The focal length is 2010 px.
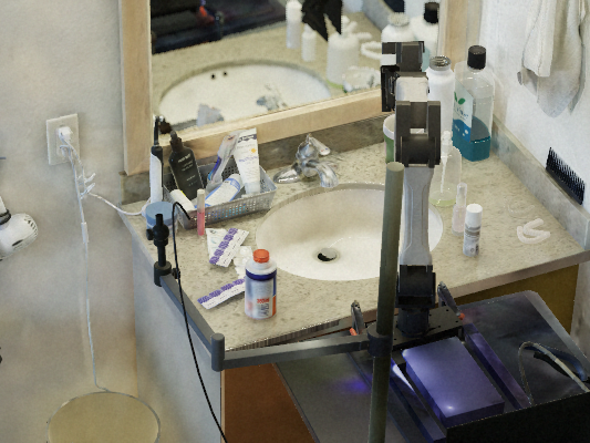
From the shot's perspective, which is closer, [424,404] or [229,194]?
[424,404]

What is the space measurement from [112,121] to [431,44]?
2.547 feet

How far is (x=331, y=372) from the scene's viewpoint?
4.038 meters

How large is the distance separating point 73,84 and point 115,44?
4.87 inches

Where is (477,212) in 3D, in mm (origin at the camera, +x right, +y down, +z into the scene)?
(389, -20, 4281)

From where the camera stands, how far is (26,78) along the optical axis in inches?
165.77

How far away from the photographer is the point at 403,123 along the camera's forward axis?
13.011 feet

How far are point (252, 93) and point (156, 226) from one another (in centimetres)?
91.7

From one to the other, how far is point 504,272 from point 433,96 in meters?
0.472

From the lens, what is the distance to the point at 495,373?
3.985m

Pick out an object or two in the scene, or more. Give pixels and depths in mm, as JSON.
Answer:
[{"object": "grey basket", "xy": [241, 203], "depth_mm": 4421}, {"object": "hair dryer", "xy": [19, 235], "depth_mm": 4342}, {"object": "towel", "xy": [561, 80], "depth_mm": 4249}, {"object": "white tube", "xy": [249, 138], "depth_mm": 4503}, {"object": "electric toothbrush", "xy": [154, 175], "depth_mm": 4388}]

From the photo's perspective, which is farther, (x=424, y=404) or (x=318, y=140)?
(x=318, y=140)

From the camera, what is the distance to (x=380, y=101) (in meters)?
4.625

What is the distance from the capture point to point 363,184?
15.000ft

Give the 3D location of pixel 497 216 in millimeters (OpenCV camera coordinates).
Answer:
(451, -11, 4472)

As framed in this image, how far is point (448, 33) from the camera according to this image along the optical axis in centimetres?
460.3

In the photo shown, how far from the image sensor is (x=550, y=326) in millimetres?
4168

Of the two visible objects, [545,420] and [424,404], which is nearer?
[545,420]
